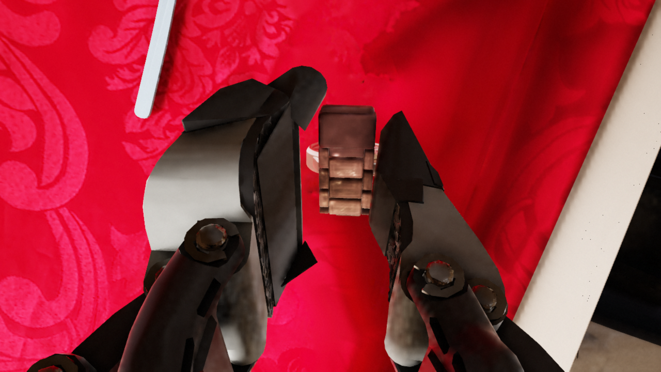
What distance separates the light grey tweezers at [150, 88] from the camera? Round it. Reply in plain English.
The camera is 11 inches from the light grey tweezers at [150, 88].
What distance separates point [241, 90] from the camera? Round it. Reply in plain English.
The camera is 4 inches from point [241, 90].
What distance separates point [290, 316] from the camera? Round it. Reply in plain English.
The camera is 12 inches from point [290, 316].
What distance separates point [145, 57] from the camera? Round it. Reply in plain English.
The camera is 11 inches from point [145, 57].
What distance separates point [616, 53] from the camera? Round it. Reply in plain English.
The camera is 11 inches from point [616, 53].
